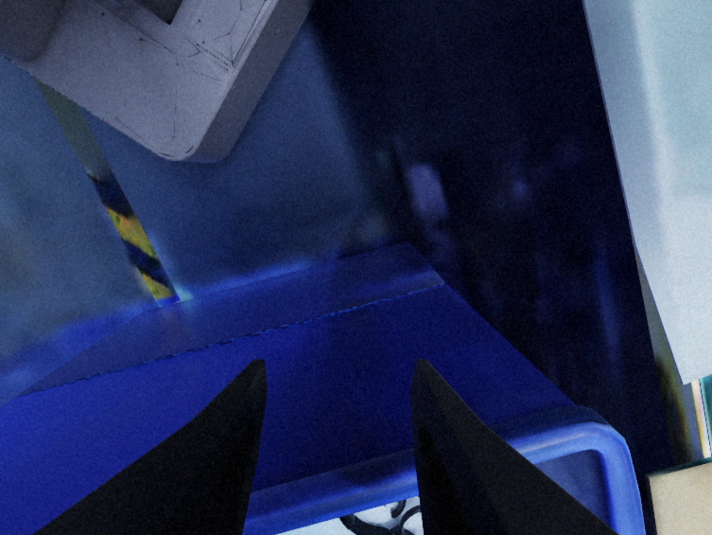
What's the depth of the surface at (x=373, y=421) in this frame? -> ~12.5 inches
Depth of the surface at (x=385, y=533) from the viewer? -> ~26.1 inches
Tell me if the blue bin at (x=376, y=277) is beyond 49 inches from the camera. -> no
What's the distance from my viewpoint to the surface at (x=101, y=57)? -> ~25.6 inches
